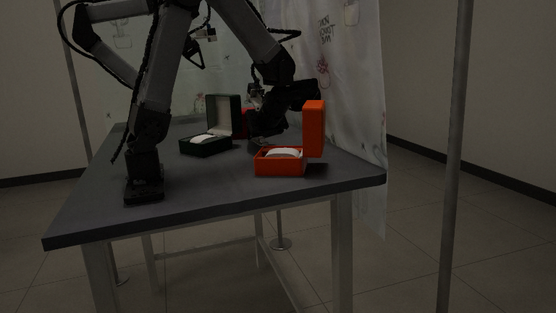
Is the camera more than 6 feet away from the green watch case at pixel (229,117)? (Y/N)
N
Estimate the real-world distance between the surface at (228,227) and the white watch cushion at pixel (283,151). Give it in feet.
4.9
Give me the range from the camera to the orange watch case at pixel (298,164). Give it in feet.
2.4
